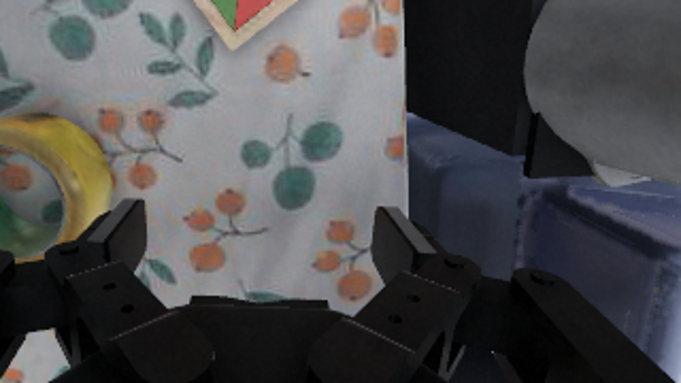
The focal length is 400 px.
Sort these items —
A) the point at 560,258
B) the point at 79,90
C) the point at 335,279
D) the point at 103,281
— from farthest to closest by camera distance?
1. the point at 560,258
2. the point at 335,279
3. the point at 79,90
4. the point at 103,281

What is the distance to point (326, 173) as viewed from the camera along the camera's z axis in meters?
0.30

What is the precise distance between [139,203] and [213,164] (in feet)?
0.52

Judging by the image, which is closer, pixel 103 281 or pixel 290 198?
pixel 103 281

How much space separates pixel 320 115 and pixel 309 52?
0.04 meters

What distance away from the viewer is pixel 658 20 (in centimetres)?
23.8

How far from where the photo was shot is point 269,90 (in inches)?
10.77

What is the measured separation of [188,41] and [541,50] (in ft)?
0.76

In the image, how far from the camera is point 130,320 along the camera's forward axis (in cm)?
6.7

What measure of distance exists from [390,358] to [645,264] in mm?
391

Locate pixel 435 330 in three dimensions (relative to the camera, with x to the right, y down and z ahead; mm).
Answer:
(15, 25, 82)

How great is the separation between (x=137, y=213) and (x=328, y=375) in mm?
97

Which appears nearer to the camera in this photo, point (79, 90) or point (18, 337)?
point (18, 337)

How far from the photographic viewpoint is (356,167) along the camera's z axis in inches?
12.11

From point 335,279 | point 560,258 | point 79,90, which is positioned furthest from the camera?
point 560,258

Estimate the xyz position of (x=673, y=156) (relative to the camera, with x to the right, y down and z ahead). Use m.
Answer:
(0.169, -0.022, 0.267)

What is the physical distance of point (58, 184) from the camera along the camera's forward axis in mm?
215

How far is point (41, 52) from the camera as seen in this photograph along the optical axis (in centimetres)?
22.8

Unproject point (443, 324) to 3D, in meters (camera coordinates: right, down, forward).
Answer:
(0.017, 0.025, 0.088)

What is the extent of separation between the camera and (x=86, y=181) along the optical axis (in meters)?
0.23

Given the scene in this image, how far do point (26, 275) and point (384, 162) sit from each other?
0.823 feet

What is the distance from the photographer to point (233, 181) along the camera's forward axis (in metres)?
0.29
